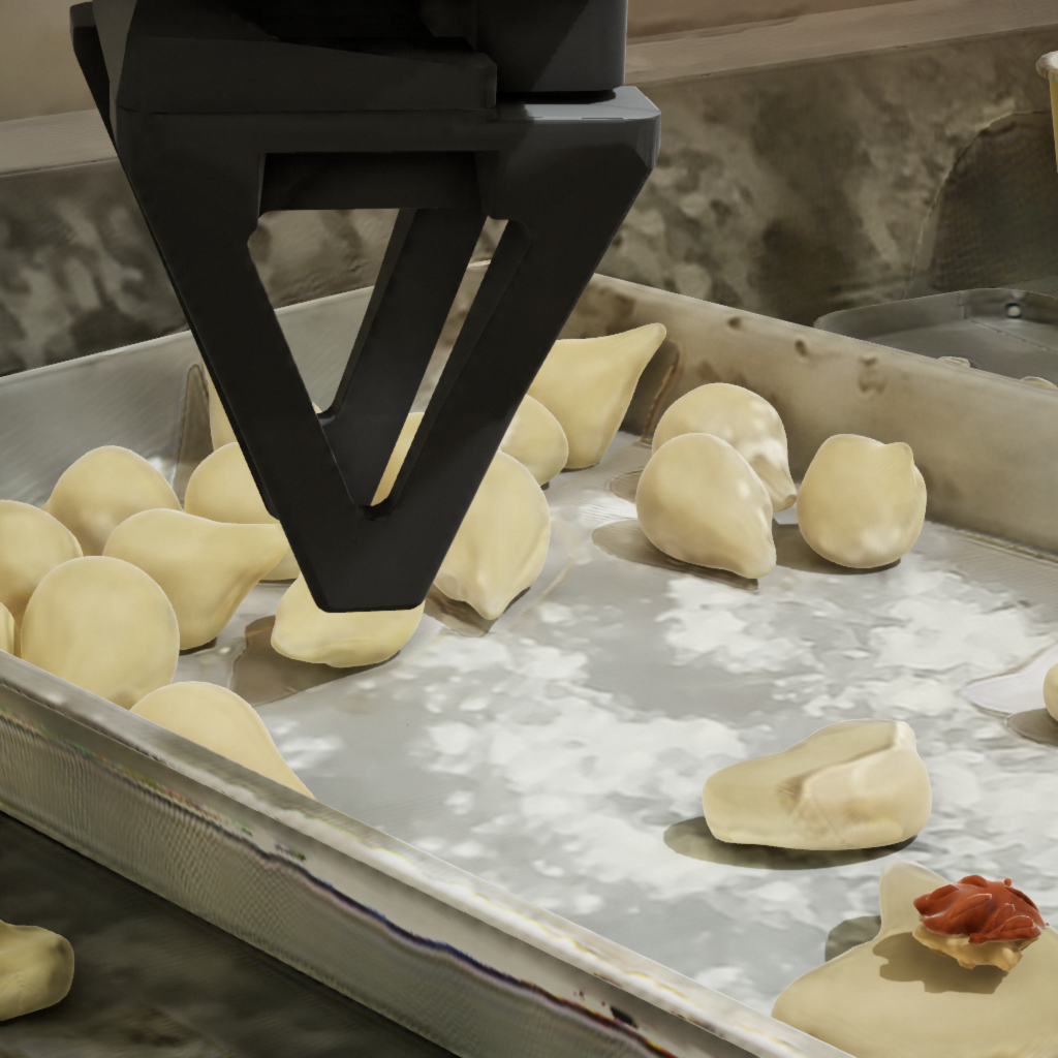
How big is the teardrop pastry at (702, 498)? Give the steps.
Real size ≈ 3.3 cm
Edge pixels: (638, 482), (771, 517)
Size in the image = √((771 - 638)² + (517 - 482)²) = 138 px
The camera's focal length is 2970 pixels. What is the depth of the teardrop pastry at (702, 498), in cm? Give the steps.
Distance = focal length · real size / size in the image = 2970 · 3.3 / 138 = 71.0 cm
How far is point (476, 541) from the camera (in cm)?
65.7
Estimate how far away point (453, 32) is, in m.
0.388
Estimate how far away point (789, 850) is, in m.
0.556
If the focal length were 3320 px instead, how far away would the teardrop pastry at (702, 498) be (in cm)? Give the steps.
Distance = focal length · real size / size in the image = 3320 · 3.3 / 138 = 79.4 cm
